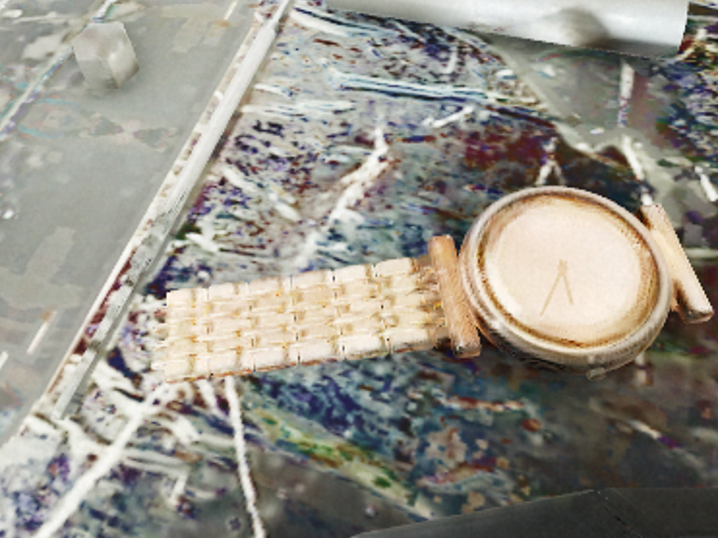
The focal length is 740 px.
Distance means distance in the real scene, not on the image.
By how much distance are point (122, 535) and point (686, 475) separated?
0.337 feet

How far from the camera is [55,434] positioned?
0.503 feet

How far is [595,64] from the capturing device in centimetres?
19.5

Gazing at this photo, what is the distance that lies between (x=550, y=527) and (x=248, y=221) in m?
0.155

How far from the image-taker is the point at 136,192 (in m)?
0.181

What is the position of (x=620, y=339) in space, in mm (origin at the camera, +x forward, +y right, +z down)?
(151, 49, 12)

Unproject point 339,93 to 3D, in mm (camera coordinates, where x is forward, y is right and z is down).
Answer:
(194, -6, -48)

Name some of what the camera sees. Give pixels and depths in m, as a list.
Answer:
- steel pipe (624, 33): 0.184 m
- rose gold watch (548, 266): 0.159 m

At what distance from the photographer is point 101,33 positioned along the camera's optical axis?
0.628ft

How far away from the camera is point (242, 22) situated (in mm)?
209

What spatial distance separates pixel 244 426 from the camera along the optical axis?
0.153 meters

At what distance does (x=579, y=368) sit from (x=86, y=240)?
0.113 m

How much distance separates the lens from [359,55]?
0.201 metres

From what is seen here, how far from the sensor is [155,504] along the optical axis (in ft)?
0.481

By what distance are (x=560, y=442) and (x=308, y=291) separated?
0.057 meters
